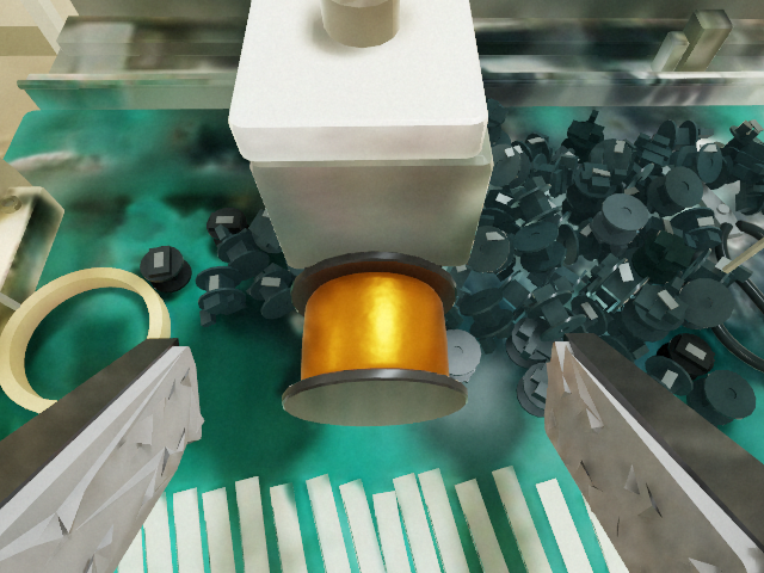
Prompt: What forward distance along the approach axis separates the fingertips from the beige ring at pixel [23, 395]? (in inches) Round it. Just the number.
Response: 8

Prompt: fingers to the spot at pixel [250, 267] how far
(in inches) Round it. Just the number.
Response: 11

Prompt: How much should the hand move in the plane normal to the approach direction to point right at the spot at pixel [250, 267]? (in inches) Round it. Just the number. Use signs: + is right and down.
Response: -4, 2

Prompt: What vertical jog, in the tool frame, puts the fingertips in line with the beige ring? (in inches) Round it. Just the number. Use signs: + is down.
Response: 4

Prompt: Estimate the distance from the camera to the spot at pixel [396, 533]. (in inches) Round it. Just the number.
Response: 11

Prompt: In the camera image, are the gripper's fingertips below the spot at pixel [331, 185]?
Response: yes

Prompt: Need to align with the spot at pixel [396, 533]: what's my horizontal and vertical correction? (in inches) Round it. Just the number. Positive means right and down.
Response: 0, 7

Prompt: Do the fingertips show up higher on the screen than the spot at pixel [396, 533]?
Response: yes

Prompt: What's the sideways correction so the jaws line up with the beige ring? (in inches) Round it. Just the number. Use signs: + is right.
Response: -9

